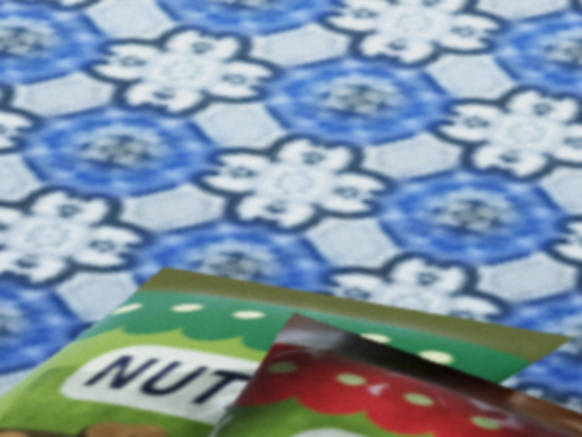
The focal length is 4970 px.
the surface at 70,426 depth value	94.5 cm.
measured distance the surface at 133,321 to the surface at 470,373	6.7 cm.
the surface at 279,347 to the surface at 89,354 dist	4.0 cm.
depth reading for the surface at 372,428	92.6 cm.
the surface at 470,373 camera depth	97.2 cm.
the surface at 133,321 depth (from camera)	98.0 cm.
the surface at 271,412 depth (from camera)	93.0 cm.
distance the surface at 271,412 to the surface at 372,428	2.0 cm.
